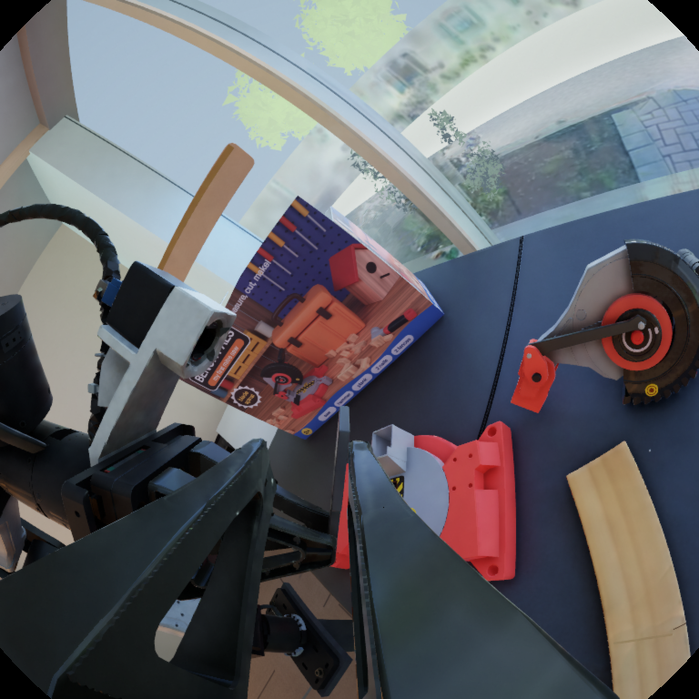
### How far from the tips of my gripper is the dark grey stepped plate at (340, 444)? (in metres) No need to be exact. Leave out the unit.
0.03

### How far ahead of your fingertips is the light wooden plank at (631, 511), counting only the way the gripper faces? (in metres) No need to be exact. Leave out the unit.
0.03

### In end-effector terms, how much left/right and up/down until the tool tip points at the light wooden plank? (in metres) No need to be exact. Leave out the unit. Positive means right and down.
[0.23, 0.12]

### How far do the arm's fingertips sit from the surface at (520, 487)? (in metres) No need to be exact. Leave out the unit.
0.28

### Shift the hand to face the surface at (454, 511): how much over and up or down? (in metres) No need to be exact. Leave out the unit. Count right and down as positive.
[0.11, 0.19]

